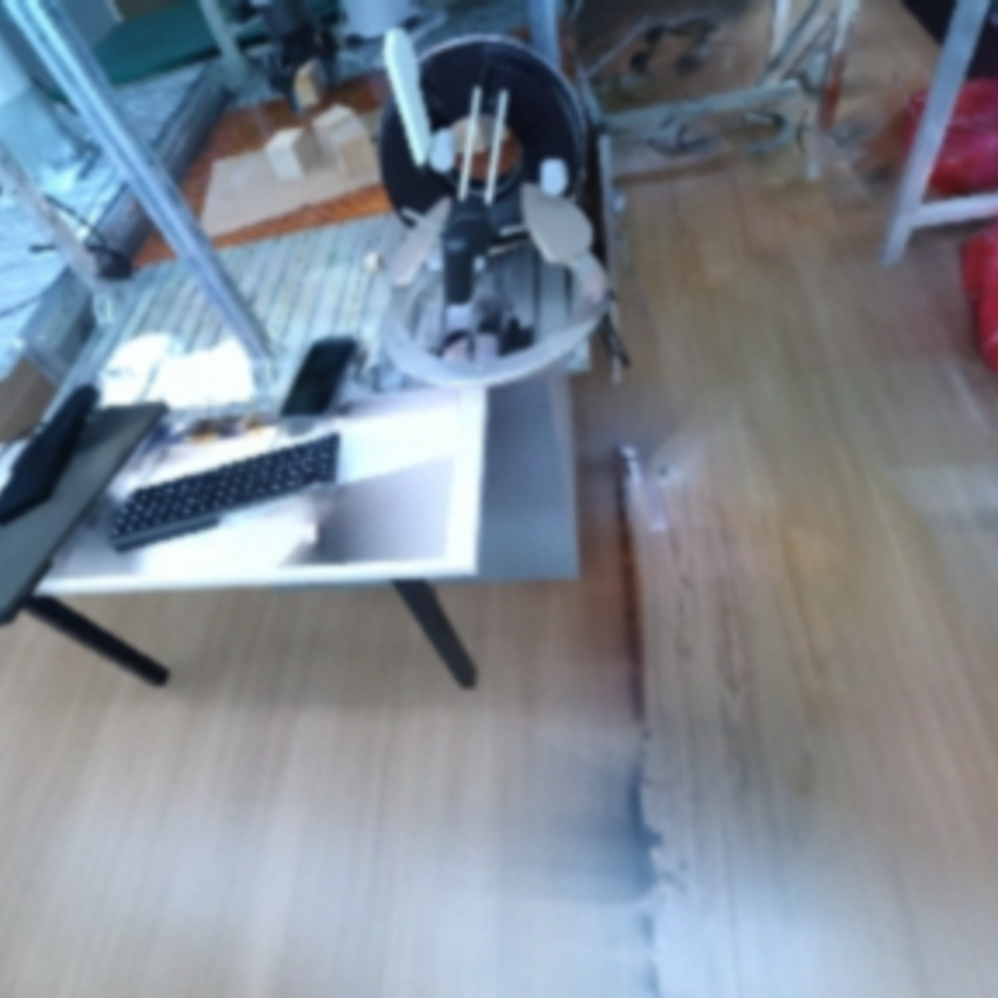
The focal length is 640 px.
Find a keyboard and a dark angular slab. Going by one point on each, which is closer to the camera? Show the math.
Keyboard: pixel (140, 521), depth ≈ 76.2 cm
Dark angular slab: pixel (43, 462), depth ≈ 83.9 cm
Compare the depths: 76.2 < 83.9
Closer to the camera: keyboard
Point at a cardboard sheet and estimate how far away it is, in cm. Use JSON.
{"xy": [247, 202], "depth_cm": 118.4}
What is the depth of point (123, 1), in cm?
239.3
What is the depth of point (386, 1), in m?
1.417
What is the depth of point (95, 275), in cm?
104.8
